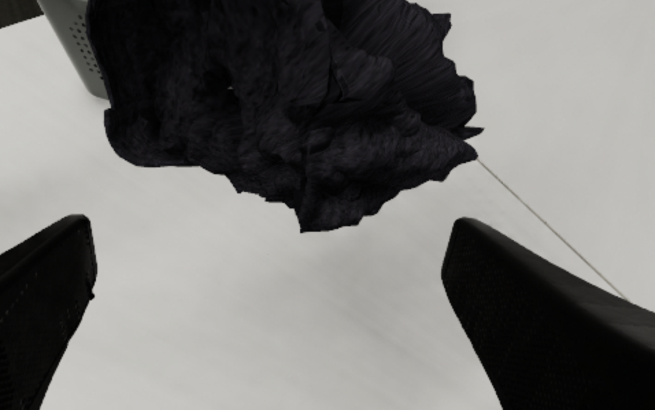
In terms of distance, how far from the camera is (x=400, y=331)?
0.435 metres

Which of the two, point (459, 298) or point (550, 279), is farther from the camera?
point (459, 298)

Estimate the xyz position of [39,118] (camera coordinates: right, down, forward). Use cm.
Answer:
(-37.6, -11.2, 51.8)

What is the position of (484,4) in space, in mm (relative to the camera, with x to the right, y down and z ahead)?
(248, -323, 722)

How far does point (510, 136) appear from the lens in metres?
0.579

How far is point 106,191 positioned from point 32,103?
0.189 meters

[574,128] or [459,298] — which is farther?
[574,128]

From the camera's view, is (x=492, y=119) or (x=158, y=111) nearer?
(x=158, y=111)

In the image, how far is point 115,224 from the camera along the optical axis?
456mm

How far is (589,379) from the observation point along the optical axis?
0.265 ft

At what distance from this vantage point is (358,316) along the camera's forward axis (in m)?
0.437

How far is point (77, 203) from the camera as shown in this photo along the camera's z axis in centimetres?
46.3

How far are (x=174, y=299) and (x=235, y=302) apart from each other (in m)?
0.061

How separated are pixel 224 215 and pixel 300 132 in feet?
1.128

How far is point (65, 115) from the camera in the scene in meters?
0.524

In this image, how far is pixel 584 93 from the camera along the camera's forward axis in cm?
63.3

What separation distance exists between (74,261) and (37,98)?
0.566 metres
